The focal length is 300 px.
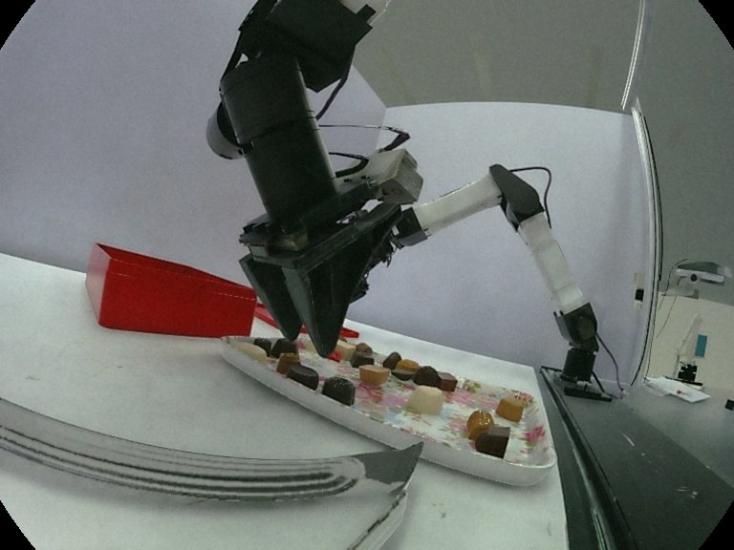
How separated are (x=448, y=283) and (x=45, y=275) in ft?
3.270

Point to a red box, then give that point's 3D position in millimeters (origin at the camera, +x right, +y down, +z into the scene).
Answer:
(230,307), at (-161, 39, 324)

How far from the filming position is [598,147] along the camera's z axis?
72.7cm

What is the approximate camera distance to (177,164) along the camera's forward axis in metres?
0.523

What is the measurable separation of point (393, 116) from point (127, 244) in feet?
3.624

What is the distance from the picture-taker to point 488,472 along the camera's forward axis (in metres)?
0.132

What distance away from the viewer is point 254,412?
0.547 ft

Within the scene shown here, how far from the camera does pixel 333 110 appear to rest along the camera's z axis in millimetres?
905

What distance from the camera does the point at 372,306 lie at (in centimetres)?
104.3

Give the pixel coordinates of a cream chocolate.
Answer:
(433, 402)

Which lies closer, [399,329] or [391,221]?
[391,221]

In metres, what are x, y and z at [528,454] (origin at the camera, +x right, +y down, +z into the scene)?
(0.114, 0.126, 0.160)

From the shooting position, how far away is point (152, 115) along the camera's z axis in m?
0.440

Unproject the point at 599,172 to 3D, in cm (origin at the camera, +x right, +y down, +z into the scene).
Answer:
(76.2, -33.6, 72.1)

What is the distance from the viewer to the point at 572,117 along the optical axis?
2.567ft

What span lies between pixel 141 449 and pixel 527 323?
0.907m

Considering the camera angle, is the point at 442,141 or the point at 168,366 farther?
the point at 442,141

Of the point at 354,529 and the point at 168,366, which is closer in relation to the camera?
the point at 354,529

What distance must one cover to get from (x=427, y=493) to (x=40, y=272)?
1.796ft
